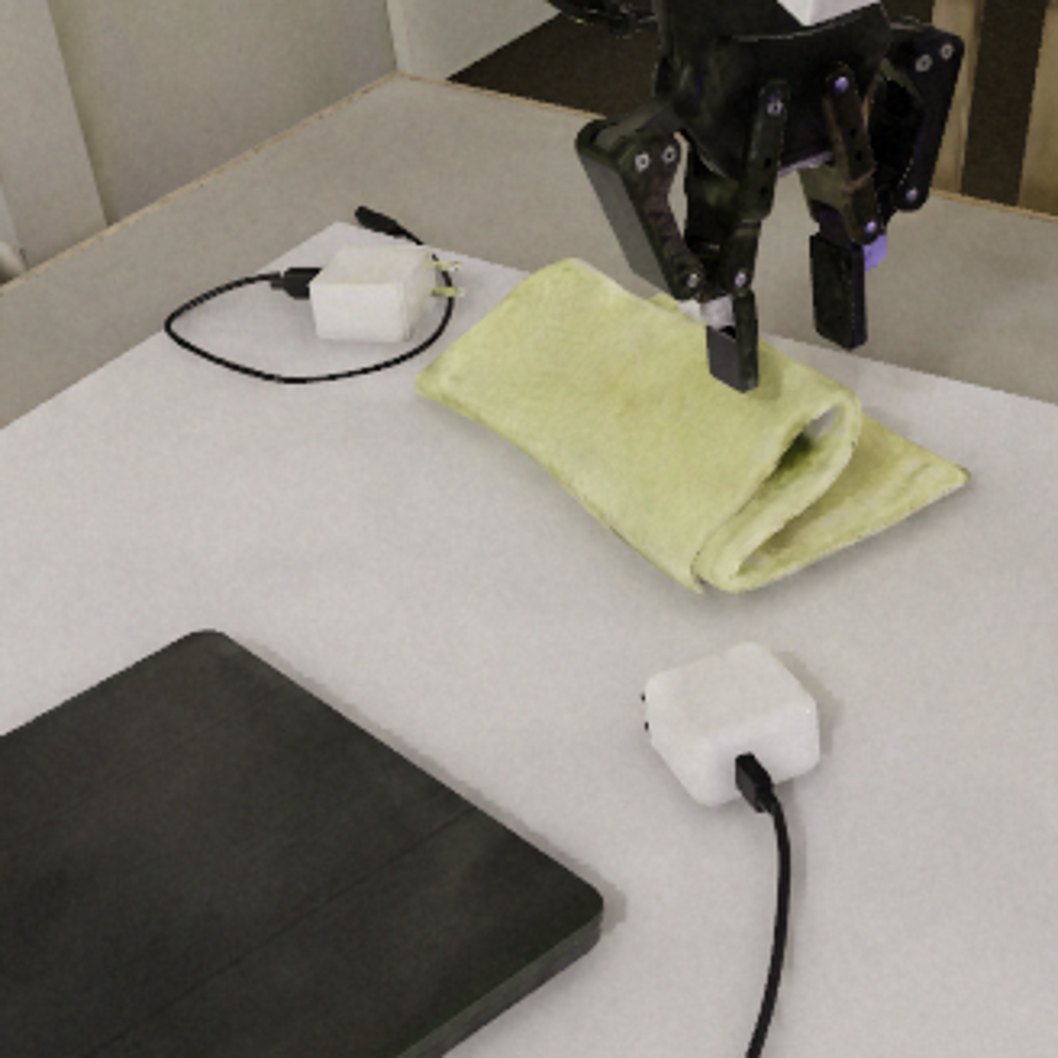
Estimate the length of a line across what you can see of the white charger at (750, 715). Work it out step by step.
Actual size ~ 5.2 cm
Edge pixels: (658, 749), (809, 695)
Size in pixels = sqrt((809 - 658)**2 + (749 - 695)**2) = 160 px
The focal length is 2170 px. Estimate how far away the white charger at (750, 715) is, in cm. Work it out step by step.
Depth = focal length * actual size / size in pixels = 2170 * 5.2 / 160 = 70.5 cm
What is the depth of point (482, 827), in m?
0.67
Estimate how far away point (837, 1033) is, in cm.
60.6
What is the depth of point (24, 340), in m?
1.00
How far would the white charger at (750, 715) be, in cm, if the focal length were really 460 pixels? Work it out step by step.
Depth = focal length * actual size / size in pixels = 460 * 5.2 / 160 = 14.9 cm
